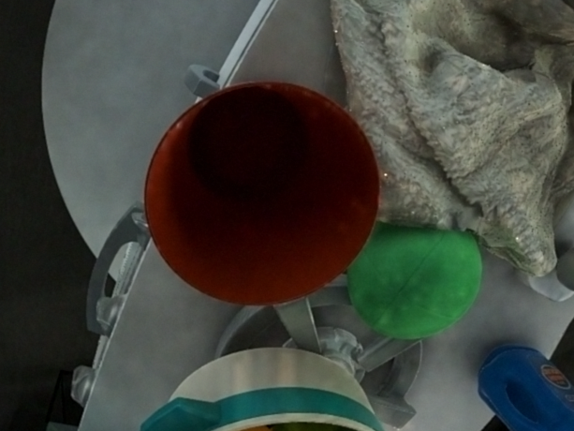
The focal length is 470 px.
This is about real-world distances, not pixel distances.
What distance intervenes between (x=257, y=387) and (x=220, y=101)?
13.0 cm

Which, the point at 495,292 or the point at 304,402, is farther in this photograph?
the point at 495,292

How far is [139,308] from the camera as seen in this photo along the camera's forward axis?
0.249 m

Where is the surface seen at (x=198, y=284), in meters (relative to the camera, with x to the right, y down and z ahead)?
(-0.030, 0.023, 0.156)

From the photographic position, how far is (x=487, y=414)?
1.103 feet

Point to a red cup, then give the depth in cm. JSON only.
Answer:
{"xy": [235, 156], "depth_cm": 22.4}

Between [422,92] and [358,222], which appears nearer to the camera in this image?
[358,222]

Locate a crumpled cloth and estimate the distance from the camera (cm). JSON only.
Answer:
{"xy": [520, 69], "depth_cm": 21.3}

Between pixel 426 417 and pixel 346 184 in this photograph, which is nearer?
pixel 346 184

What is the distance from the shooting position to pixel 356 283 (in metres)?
0.226

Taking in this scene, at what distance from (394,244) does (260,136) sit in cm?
8.1

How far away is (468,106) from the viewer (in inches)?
7.27

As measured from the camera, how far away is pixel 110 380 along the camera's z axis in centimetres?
26.5

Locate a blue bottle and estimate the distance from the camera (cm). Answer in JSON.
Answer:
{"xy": [537, 382], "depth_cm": 26.0}

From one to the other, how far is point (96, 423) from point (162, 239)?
200mm

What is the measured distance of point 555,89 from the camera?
19.3 cm

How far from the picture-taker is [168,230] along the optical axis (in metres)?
0.160

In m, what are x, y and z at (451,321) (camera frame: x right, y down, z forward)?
(0.080, 0.052, 0.215)

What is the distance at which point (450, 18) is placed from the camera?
0.652ft
